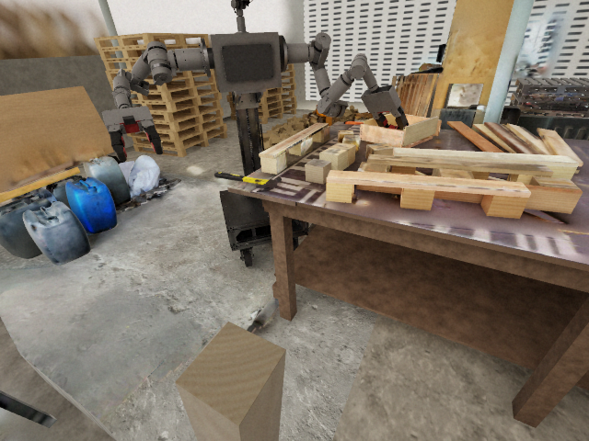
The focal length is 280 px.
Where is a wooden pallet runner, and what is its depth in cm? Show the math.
Location: (420, 197)
Opposite edges: (427, 210), (429, 176)
Size in pixels = √((429 - 427)² + (210 - 176)²) = 34 px
Actual size ≈ 11.0 cm
Distance = focal length × actual size / size in pixels = 280 × 11.0 / 34 = 90.6 cm
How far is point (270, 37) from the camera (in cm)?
132.1
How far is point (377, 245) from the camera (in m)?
1.69
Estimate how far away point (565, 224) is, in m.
0.81
